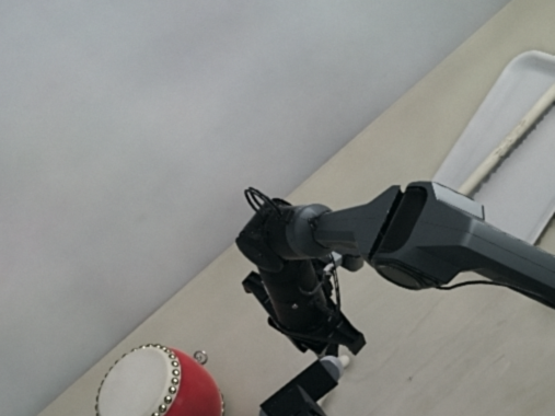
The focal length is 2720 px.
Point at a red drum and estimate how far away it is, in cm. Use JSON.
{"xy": [158, 406], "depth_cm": 315.2}
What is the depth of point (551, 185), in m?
3.070
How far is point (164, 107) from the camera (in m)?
3.215
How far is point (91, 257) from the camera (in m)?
3.321
